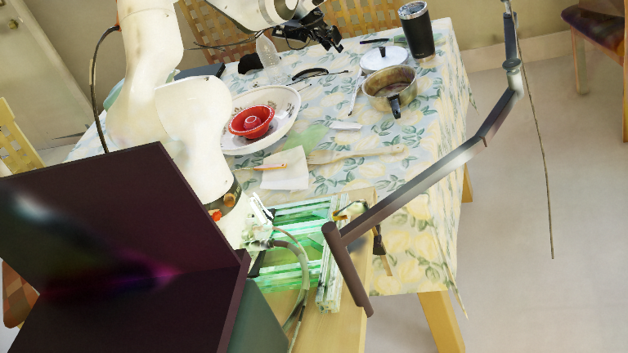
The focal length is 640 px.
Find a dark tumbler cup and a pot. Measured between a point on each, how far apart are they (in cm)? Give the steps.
Dark tumbler cup: pixel (418, 45), depth ≈ 191.6 cm
Pot: pixel (395, 91), depth ≈ 188.4 cm
Offset in the image plane ≈ 16.0 cm
Depth offset = 191.6 - 188.4 = 3.2 cm
Total distance = sqrt(offset in the image plane^2 + depth offset^2) = sqrt(16.0^2 + 3.2^2) = 16.3 cm
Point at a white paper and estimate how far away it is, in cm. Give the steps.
Pixel: (291, 180)
Edges: (262, 176), (307, 166)
Apparent size = sqrt((307 - 262)^2 + (176 - 166)^2) = 46 px
Physical size ≈ 13.2 cm
Distance = focal length * physical size / apparent size = 640 * 13.2 / 46 = 183.7 cm
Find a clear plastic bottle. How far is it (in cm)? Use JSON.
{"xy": [275, 71], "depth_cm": 213.5}
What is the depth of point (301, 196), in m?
1.648
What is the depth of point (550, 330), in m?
1.956
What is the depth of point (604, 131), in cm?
254.8
